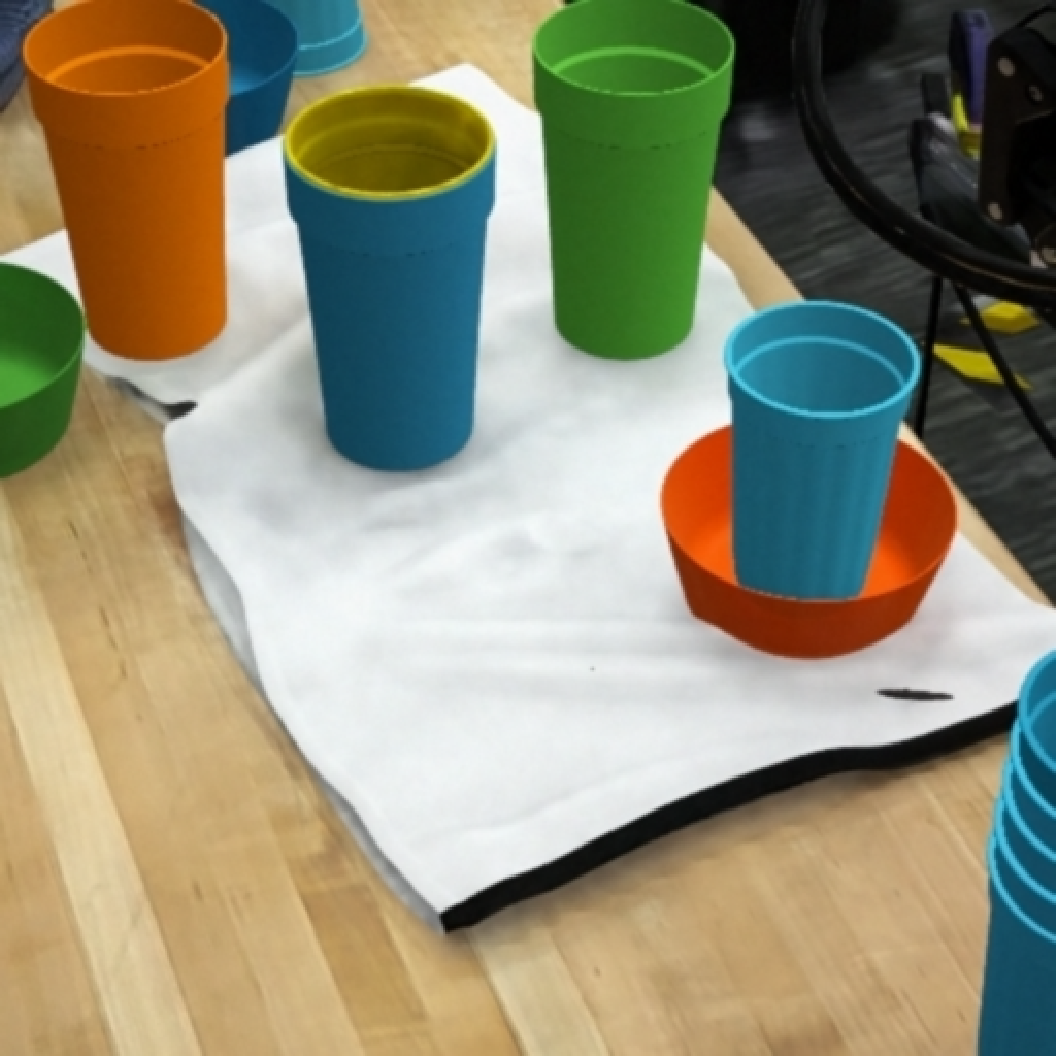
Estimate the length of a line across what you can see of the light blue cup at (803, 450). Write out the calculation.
Real size ≈ 6.3 cm
Edges: (732, 450), (894, 450)
Size in pixels = 894 − 732 = 162 px
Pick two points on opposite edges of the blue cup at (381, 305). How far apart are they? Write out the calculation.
Real size ≈ 7.3 cm
Edges: (309, 305), (480, 305)
Size in pixels = 480 − 309 = 171 px
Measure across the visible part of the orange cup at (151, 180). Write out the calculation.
Real size ≈ 7.5 cm
Edges: (56, 180), (224, 180)
Size in pixels = 224 − 56 = 168 px
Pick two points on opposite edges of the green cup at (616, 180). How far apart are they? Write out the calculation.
Real size ≈ 7.4 cm
Edges: (547, 180), (711, 180)
Size in pixels = 711 − 547 = 164 px
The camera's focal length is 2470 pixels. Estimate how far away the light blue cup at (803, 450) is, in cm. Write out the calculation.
Distance from the camera = focal length × real size ÷ size in pixels = 2470 × 6.3 ÷ 162 = 96.1 cm
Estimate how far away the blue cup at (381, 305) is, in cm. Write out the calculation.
Distance from the camera = focal length × real size ÷ size in pixels = 2470 × 7.3 ÷ 171 = 105.4 cm
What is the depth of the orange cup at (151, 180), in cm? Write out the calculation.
Distance from the camera = focal length × real size ÷ size in pixels = 2470 × 7.5 ÷ 168 = 110.3 cm
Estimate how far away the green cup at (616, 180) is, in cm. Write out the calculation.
Distance from the camera = focal length × real size ÷ size in pixels = 2470 × 7.4 ÷ 164 = 111.5 cm
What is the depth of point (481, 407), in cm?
112.2
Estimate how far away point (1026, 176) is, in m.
0.652
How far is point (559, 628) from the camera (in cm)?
99.2
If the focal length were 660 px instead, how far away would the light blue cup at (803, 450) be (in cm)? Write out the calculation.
Distance from the camera = focal length × real size ÷ size in pixels = 660 × 6.3 ÷ 162 = 25.7 cm
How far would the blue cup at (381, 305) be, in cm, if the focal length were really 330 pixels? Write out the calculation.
Distance from the camera = focal length × real size ÷ size in pixels = 330 × 7.3 ÷ 171 = 14.1 cm
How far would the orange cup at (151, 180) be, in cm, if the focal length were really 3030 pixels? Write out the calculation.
Distance from the camera = focal length × real size ÷ size in pixels = 3030 × 7.5 ÷ 168 = 135.3 cm
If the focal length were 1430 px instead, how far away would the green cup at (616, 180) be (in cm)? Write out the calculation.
Distance from the camera = focal length × real size ÷ size in pixels = 1430 × 7.4 ÷ 164 = 64.5 cm
